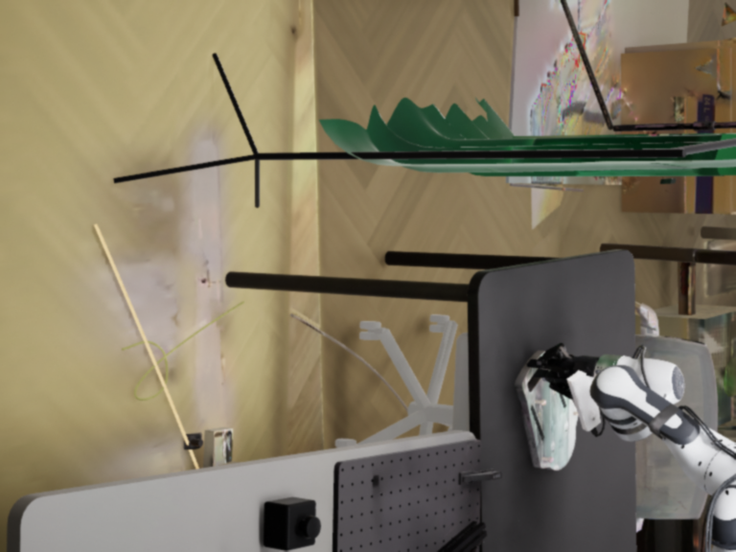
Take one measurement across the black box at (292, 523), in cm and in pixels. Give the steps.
True size ≈ 10.0 cm
Edges: (263, 523), (321, 523)
Size in pixels = 321 − 263 = 58 px
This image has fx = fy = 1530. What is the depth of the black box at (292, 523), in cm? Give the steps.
Distance = focal length × true size / size in pixels = 1530 × 10.0 / 58 = 263.8 cm
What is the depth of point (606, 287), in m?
3.599
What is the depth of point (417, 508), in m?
3.000
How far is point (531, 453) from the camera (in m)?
3.358
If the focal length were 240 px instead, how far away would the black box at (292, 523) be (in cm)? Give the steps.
Distance = focal length × true size / size in pixels = 240 × 10.0 / 58 = 41.4 cm
